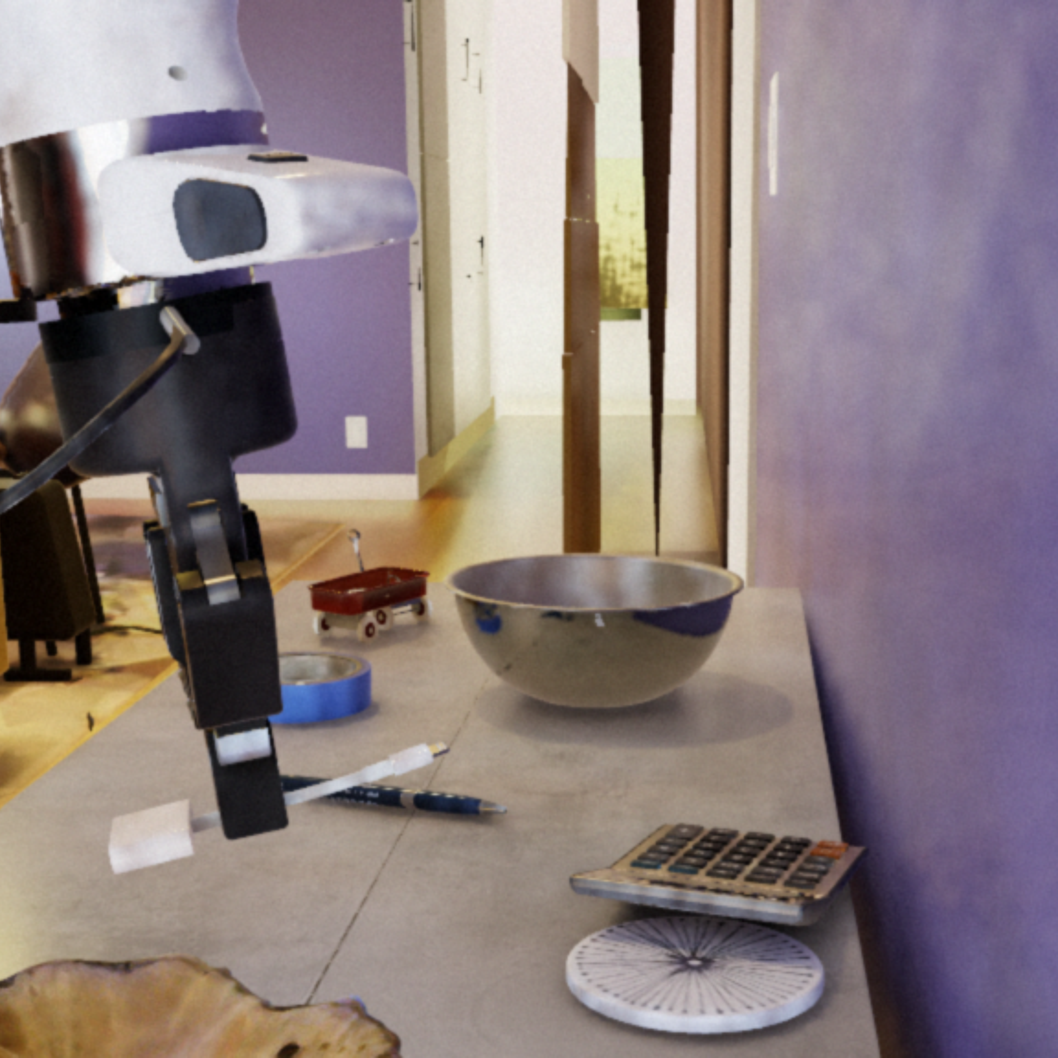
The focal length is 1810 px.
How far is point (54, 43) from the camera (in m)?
0.529
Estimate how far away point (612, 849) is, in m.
0.896
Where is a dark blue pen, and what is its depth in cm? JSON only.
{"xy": [425, 796], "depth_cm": 95.1}
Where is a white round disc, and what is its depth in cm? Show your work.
Location: (706, 978)
Endpoints: (566, 974), (824, 974)
Apparent size = 824 - 566 = 258 px
Actual size ≈ 10.3 cm
Depth = focal length * actual size / apparent size = 1810 * 10.3 / 258 = 72.3 cm
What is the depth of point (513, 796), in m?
0.982
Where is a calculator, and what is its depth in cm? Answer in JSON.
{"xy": [794, 888], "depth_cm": 79.5}
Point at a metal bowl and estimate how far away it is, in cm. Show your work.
Location: (535, 621)
Endpoints: (464, 630), (725, 630)
Apparent size = 725 - 464 = 261 px
Actual size ≈ 16.6 cm
Depth = focal length * actual size / apparent size = 1810 * 16.6 / 261 = 115.1 cm
